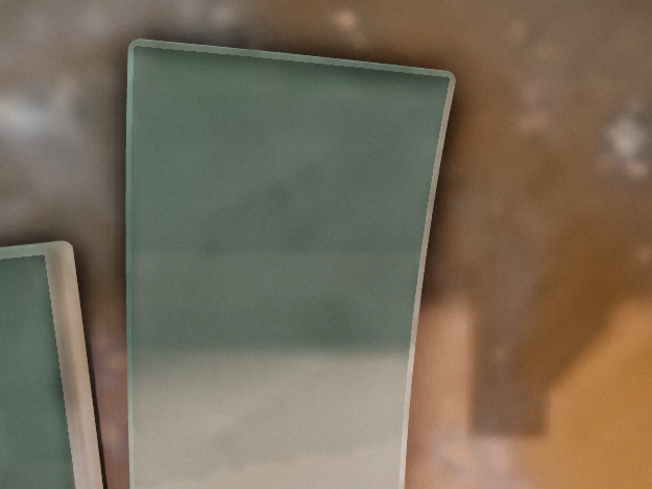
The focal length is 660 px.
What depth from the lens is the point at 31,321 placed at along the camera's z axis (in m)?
0.104

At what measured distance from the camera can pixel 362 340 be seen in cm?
10.7

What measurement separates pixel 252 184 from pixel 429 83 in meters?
0.031

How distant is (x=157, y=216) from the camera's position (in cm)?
10.3

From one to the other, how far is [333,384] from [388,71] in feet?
0.166

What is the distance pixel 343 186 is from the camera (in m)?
0.104

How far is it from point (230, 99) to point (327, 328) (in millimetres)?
39

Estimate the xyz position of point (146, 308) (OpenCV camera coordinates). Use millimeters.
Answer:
(-29, 10, 105)

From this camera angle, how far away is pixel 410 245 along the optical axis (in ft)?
0.346

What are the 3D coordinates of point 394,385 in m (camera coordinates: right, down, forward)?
(0.011, 0.023, 0.108)

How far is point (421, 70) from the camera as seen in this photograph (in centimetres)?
10.3

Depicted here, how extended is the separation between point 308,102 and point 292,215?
0.018 meters

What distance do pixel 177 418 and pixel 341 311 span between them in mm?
32

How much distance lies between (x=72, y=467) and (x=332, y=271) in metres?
0.054

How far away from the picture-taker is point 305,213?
4.10 inches

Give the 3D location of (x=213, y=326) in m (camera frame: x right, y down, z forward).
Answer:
(-0.018, 0.013, 0.106)

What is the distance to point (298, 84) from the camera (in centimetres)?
10.2

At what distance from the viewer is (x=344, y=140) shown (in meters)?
0.103
